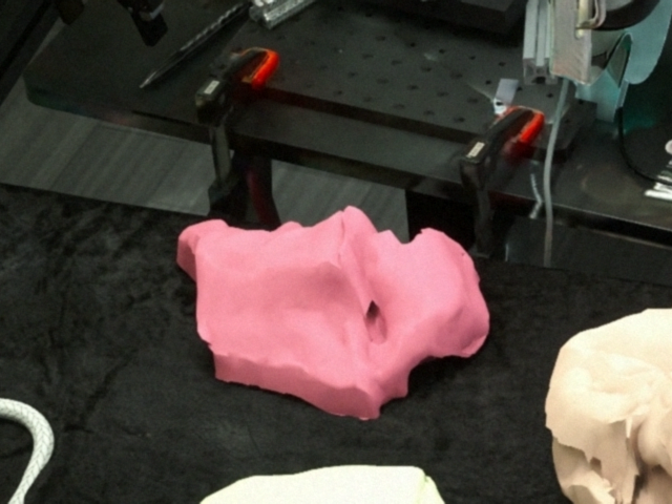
Query: What's the camera's distance to pixel 591,497? I need it in meters. No need to be exact. Number only.
Result: 2.1
Query: Is pixel 392,286 out past 1 m from the camera? Return a boolean.
Result: True
Query: Compute the depth of the pink cloth at 300,321 in camera coordinates. I need it in meters. No need to be exact. Number only.
Result: 2.3
Query: what depth is the pen at 172,60 at
I need it in meters. No need to be exact. Number only.
Result: 2.5
Query: What distance separates pixel 436,392 from the camera? I need it in meters. No need to be exact. Number only.
Result: 2.3
